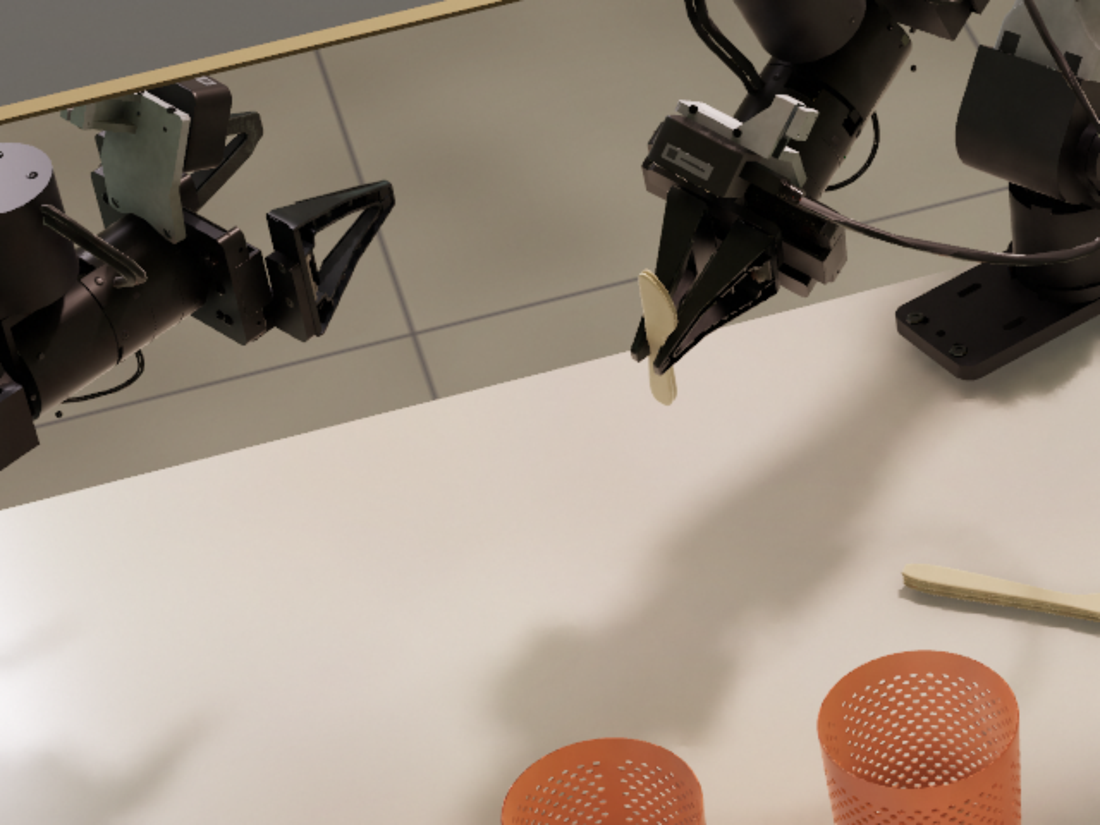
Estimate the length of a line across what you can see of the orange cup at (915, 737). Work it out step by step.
Actual span ≈ 9.5 cm
Edges: (818, 737), (1019, 737)
Span in the image = 1019 - 818 = 201 px
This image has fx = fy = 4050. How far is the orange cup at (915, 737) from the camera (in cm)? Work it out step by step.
Depth = focal length · actual span / span in the image = 4050 · 9.5 / 201 = 191.4 cm
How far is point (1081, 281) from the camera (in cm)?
219.9
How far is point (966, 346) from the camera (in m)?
2.19
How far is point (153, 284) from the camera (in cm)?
192.0
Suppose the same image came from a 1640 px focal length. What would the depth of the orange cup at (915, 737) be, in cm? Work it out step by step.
Depth = focal length · actual span / span in the image = 1640 · 9.5 / 201 = 77.5 cm
